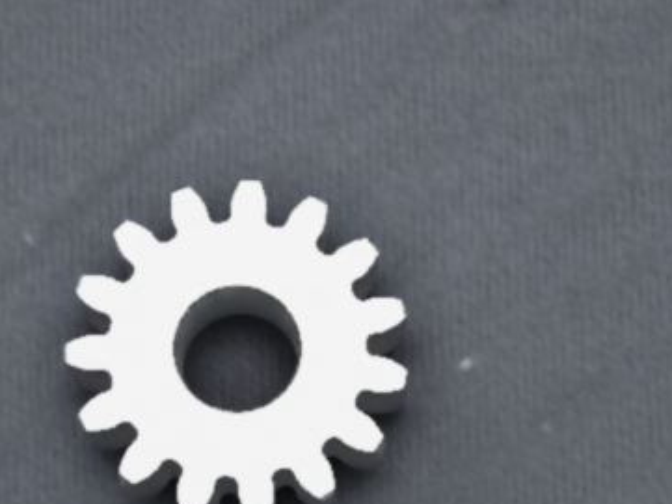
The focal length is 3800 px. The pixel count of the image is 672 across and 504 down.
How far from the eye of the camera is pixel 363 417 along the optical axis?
1.514 feet

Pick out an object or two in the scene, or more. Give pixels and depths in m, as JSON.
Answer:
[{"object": "metallic planetary gear", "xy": [142, 413], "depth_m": 0.461}]

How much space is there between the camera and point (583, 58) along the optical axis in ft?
1.62

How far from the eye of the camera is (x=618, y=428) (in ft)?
1.60

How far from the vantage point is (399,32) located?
19.46 inches

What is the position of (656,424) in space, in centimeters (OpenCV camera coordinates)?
(4.1, 2.2, 48.7)

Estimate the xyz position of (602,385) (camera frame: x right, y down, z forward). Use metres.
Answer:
(0.034, 0.017, 0.488)

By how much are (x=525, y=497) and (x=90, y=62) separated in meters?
0.08

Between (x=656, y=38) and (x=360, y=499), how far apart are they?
71mm

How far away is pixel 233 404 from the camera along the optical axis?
0.49 meters

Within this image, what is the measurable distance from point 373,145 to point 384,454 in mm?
40

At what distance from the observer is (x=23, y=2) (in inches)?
19.47

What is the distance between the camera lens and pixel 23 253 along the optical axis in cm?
49.0

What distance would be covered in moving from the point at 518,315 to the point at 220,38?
0.05 metres

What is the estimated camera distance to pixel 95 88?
0.49 meters
